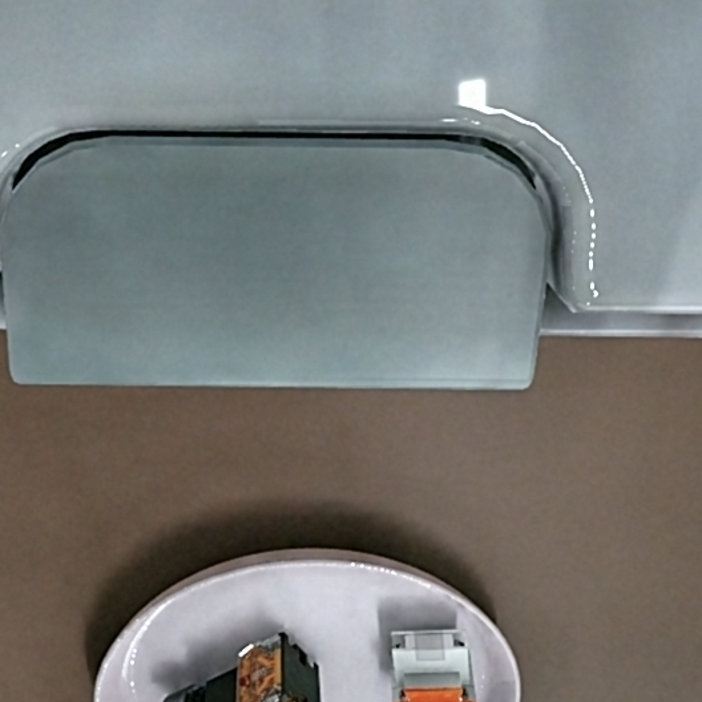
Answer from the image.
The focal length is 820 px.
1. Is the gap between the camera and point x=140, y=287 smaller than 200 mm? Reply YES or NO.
YES.
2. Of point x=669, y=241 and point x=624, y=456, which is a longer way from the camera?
point x=624, y=456
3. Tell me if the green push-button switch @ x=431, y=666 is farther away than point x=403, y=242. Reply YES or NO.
YES.
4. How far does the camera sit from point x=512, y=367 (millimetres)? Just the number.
104
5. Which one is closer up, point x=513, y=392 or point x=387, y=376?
point x=387, y=376
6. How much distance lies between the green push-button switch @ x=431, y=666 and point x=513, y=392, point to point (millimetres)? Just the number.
121
